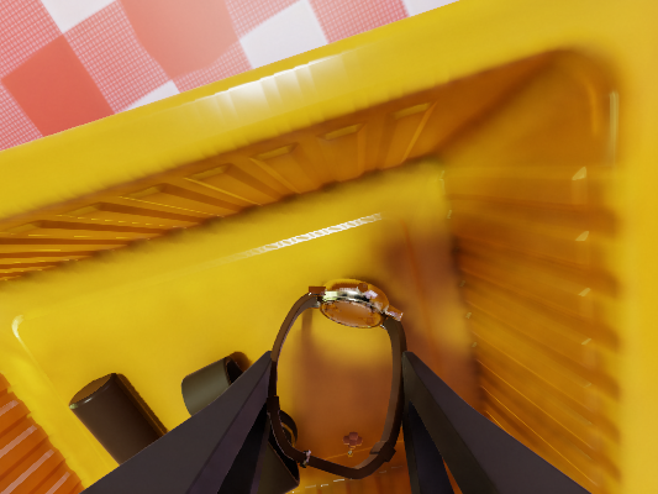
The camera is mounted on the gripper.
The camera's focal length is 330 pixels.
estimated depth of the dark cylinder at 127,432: 13.9 centimetres.
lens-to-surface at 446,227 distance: 12.5 centimetres.
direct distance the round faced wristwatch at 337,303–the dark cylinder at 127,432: 10.9 centimetres.
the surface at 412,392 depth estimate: 9.0 centimetres.
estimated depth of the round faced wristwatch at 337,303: 11.0 centimetres.
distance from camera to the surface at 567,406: 10.1 centimetres.
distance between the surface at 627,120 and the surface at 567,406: 8.6 centimetres.
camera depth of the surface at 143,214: 9.0 centimetres.
